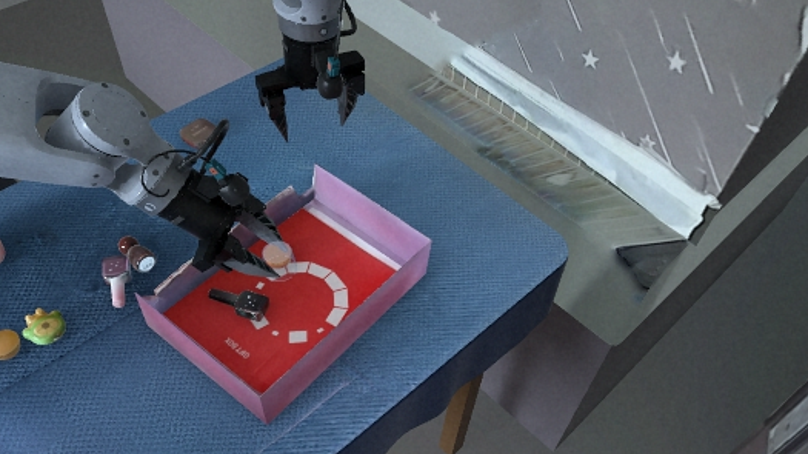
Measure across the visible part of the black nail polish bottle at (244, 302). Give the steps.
Actual span ≈ 8.2 cm
Endpoints: (209, 291), (266, 310)
Apparent span = √((266 − 209)² + (310 − 291)²) = 60 px
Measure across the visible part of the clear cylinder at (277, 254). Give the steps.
Actual span ≈ 5.0 cm
Endpoints: (274, 241), (284, 279)
Apparent span = √((284 − 274)² + (279 − 241)²) = 39 px
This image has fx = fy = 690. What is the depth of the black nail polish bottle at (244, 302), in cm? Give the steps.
Depth = focal length × actual span / apparent span = 690 × 8.2 / 60 = 94.3 cm
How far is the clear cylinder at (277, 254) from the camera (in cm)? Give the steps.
Depth = focal length × actual span / apparent span = 690 × 5.0 / 39 = 88.5 cm
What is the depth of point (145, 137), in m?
0.733
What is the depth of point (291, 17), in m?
0.784
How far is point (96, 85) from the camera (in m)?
0.708
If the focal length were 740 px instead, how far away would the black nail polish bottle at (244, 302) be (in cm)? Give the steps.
Depth = focal length × actual span / apparent span = 740 × 8.2 / 60 = 101.1 cm
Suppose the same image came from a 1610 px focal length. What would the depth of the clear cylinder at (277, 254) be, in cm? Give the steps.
Depth = focal length × actual span / apparent span = 1610 × 5.0 / 39 = 206.4 cm
